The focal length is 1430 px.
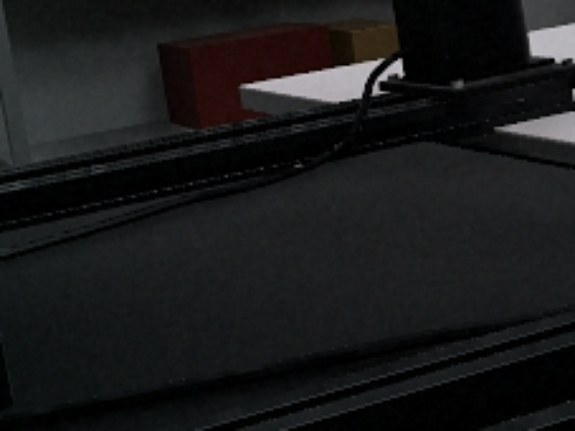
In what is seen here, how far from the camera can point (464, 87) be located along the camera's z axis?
1.007 meters

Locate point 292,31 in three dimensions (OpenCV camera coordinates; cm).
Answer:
(1.0, -36.9, 287.9)

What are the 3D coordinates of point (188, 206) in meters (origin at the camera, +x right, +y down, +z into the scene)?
(-0.061, -0.006, 0.896)

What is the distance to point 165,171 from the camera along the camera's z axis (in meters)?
0.944

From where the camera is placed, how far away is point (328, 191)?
34.50 inches

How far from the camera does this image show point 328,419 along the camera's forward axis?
41.7cm

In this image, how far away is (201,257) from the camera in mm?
752

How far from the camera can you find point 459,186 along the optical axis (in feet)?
2.725

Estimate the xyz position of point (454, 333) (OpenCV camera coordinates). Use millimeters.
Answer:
(62, 44, 533)

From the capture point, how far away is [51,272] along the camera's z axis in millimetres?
772

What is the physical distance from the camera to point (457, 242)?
2.293 feet

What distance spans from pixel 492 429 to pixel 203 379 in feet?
0.544

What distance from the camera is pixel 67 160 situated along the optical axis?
0.997 meters

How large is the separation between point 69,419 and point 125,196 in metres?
0.425

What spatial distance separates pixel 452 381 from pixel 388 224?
1.094 feet
